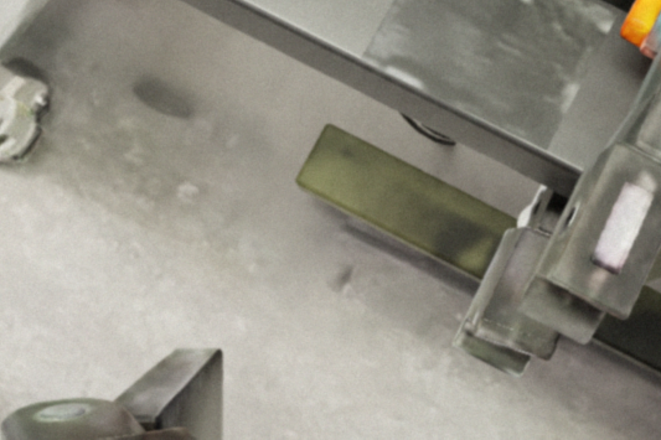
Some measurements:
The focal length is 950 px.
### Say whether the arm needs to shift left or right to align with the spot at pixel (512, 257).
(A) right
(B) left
A

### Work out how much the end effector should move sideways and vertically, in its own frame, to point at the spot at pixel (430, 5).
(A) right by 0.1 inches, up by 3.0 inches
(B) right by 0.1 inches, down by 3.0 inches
A

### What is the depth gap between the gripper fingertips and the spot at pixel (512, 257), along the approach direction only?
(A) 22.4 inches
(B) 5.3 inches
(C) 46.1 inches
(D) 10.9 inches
B

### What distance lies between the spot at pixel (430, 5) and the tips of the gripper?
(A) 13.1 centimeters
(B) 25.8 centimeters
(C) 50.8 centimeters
A

